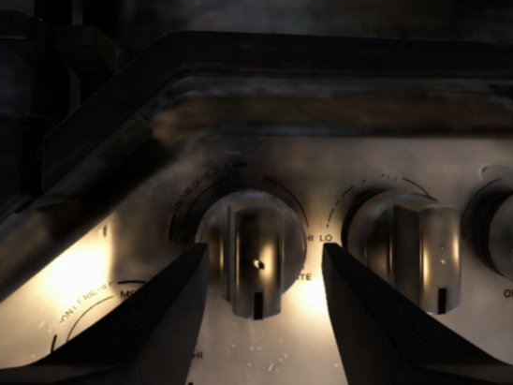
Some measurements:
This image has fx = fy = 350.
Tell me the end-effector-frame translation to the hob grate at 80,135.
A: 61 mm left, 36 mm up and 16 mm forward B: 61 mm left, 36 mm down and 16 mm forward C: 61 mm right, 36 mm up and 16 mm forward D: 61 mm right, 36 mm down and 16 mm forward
A: 61 mm left, 36 mm up and 16 mm forward

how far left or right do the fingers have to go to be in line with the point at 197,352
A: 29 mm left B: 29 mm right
A: 29 mm left

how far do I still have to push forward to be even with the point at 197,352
16 mm

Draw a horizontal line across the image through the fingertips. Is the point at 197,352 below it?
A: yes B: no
A: yes

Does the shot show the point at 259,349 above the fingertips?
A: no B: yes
A: no

